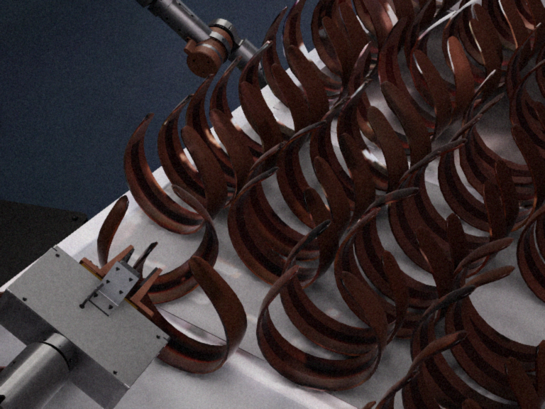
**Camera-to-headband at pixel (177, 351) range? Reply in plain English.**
It's 4.0 ft away.

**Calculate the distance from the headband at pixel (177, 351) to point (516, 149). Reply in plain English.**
I get 1.8 ft.

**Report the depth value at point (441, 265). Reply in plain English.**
3.8 ft or so.

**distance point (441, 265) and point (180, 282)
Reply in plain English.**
It comes to 1.0 ft.

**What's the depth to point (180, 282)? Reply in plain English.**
Close to 4.3 ft.

